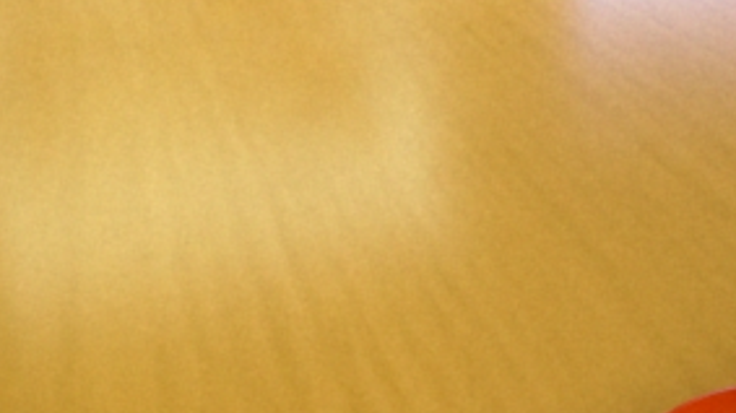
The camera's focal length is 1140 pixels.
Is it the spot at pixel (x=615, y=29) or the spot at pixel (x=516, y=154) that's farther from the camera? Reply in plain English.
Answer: It's the spot at pixel (x=615, y=29).
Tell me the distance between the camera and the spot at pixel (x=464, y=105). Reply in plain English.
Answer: It's 232 mm away.
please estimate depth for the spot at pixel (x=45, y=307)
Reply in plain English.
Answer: It's 175 mm away.
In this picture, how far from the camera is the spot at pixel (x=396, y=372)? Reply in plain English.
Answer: I'd say 152 mm.
